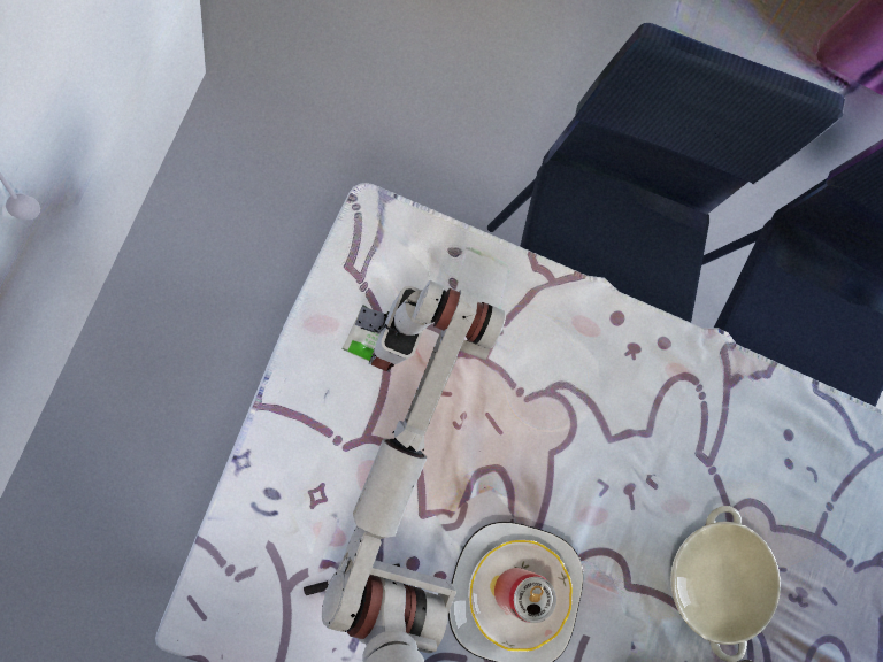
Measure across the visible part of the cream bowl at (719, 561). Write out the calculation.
Physical size ≈ 17.9 cm
Edges: (685, 539), (766, 626)
Apparent size = √((766 − 685)² + (626 − 539)²) = 119 px
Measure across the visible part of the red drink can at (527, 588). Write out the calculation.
Physical size ≈ 6.3 cm
Edges: (513, 616), (536, 574)
Apparent size = √((536 − 513)² + (616 − 574)²) = 48 px
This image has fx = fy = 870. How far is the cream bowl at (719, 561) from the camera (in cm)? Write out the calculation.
Distance from the camera = focal length × physical size ÷ apparent size = 870 × 17.9 ÷ 119 = 130.9 cm
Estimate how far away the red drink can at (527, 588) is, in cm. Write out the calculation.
Distance from the camera = focal length × physical size ÷ apparent size = 870 × 6.3 ÷ 48 = 114.2 cm
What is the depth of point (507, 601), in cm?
116.1
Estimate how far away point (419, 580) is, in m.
0.98
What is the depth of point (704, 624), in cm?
128.4
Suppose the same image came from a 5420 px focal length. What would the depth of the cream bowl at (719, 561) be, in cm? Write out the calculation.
Distance from the camera = focal length × physical size ÷ apparent size = 5420 × 17.9 ÷ 119 = 815.3 cm
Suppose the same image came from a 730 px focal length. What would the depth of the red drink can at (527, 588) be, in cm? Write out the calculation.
Distance from the camera = focal length × physical size ÷ apparent size = 730 × 6.3 ÷ 48 = 95.8 cm
